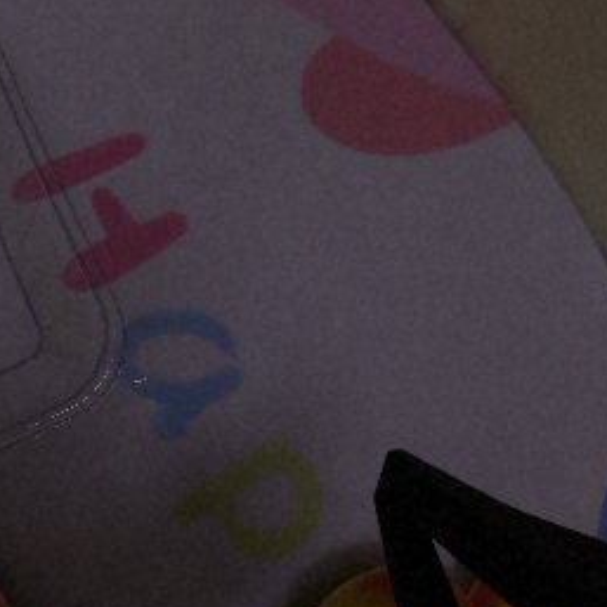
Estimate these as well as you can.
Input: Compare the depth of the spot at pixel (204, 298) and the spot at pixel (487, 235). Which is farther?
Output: spot at pixel (487, 235)
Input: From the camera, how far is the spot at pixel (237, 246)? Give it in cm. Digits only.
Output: 22.6
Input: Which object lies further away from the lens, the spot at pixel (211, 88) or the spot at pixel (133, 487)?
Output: spot at pixel (211, 88)
